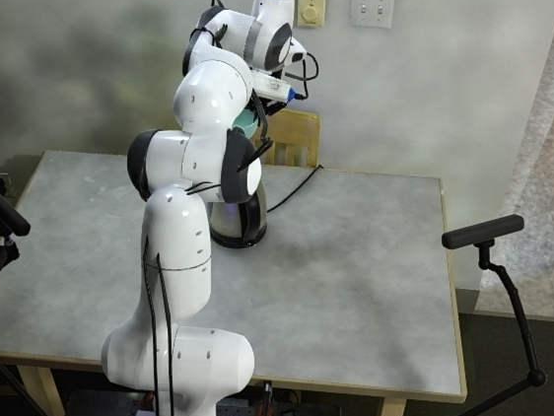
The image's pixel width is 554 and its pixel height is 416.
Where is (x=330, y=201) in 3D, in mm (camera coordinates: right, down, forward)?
(153, -18, 2068)

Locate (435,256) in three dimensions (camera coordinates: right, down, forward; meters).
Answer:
(0.416, 0.128, 1.915)

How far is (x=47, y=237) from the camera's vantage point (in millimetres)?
1949

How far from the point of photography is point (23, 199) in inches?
80.97

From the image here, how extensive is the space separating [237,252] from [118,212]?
1.210 feet

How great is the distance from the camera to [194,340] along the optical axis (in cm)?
118.3

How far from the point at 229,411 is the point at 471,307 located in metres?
1.415

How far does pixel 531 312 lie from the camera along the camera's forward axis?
275.0 centimetres

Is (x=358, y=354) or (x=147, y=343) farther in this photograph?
(x=358, y=354)

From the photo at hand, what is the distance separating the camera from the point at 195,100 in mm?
1140

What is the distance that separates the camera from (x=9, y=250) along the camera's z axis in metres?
1.540

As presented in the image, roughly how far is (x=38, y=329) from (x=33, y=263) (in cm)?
22.3

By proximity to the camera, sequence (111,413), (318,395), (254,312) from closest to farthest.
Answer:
(111,413) → (254,312) → (318,395)

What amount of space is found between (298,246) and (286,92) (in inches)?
21.22

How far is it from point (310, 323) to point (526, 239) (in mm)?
1616

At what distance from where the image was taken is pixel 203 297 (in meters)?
1.146

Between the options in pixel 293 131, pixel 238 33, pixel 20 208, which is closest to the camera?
pixel 238 33

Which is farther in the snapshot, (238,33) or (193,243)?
(238,33)

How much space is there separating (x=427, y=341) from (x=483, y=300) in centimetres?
116.4

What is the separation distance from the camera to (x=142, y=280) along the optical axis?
1.142m

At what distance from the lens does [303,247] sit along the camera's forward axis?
6.340 feet

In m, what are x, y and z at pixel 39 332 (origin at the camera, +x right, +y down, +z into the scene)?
(-0.563, 0.296, 1.716)

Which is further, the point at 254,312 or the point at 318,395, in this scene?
the point at 318,395
